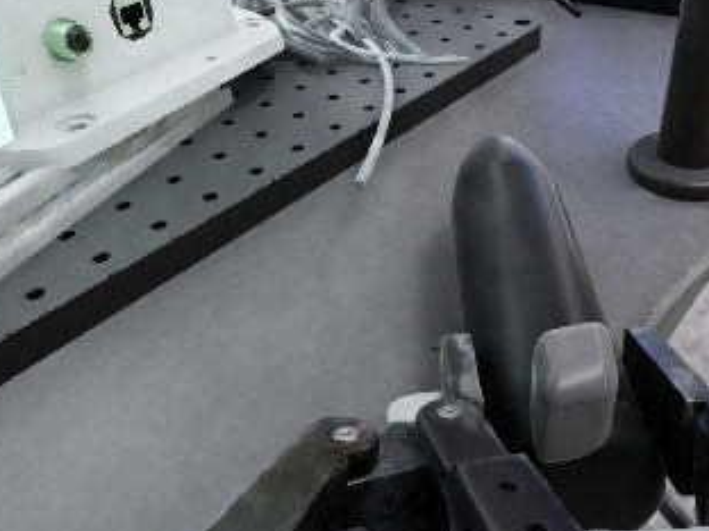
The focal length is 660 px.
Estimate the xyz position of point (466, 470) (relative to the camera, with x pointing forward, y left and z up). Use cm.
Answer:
(9.6, -1.6, -2.9)

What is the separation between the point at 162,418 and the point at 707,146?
0.766ft

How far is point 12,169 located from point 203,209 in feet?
0.236

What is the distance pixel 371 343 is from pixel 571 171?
0.139 meters

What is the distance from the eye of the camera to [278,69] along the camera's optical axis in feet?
1.284

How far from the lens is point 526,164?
21.7 cm

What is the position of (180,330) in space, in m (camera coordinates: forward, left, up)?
(0.243, 0.061, -0.023)

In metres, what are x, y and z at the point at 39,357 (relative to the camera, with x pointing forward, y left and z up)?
(0.237, 0.107, -0.031)

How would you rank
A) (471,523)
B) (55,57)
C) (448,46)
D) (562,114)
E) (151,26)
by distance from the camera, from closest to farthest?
1. (471,523)
2. (55,57)
3. (151,26)
4. (562,114)
5. (448,46)

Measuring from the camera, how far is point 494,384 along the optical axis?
0.489ft

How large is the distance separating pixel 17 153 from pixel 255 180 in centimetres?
9.0

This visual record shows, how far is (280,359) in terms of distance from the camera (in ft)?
0.739

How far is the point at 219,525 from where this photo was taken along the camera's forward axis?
9.6cm

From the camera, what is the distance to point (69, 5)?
0.894ft

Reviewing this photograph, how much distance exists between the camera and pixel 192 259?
0.889ft

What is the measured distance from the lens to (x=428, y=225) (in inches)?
10.92

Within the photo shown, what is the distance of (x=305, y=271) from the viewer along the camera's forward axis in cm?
26.2

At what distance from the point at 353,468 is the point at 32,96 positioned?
22.7cm

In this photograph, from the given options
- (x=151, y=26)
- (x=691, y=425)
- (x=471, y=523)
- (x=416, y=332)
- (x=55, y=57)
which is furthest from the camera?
(x=151, y=26)

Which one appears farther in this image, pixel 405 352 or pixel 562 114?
pixel 562 114

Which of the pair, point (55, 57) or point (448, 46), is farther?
point (448, 46)

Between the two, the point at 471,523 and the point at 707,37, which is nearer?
the point at 471,523

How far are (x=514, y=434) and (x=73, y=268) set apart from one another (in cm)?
18.1
